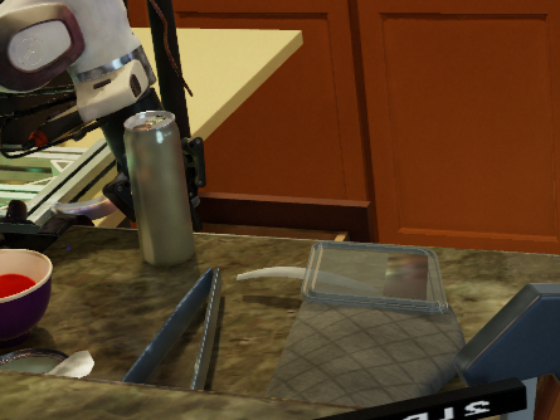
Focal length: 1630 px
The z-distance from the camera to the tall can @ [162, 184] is 1.65 metres.
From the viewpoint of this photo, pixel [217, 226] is 2.00 metres away.
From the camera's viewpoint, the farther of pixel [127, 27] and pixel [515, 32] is pixel [515, 32].
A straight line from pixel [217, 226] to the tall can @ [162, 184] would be 0.36 metres long.
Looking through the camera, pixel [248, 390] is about 1.44 metres away.
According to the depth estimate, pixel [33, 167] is 2.21 metres from the camera.
